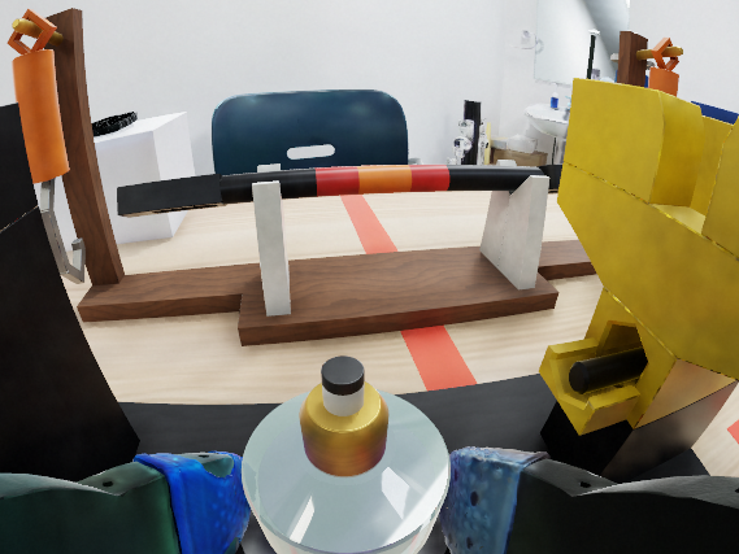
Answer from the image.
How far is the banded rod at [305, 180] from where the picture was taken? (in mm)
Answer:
143 mm
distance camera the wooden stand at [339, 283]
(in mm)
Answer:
175 mm
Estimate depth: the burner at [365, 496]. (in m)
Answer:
0.060 m
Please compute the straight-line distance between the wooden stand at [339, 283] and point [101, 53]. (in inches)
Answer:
31.4 in
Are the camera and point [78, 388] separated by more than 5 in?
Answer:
nope
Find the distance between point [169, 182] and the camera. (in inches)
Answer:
5.2 in
